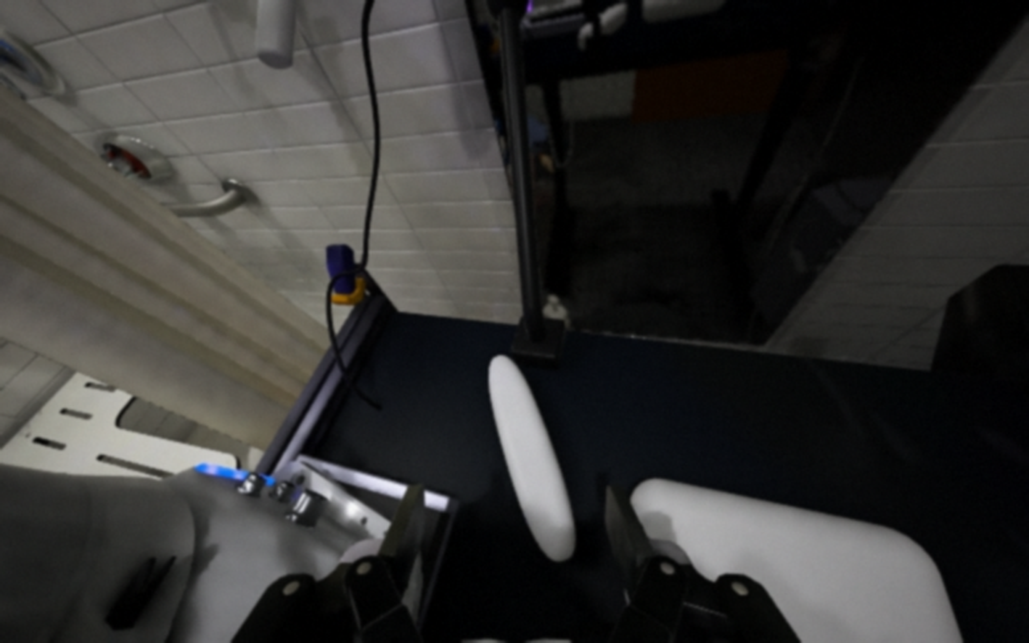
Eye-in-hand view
Does the width of the elongated white bar near x=541, y=463 exceed 2 cm? Format: JSON
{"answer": true}
depth from camera for the elongated white bar near x=541, y=463
I need it in cm. Format: JSON
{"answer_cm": 27.8}
Work out how long the elongated white bar near x=541, y=463 is. I need it in cm. Format: JSON
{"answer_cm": 17.4}
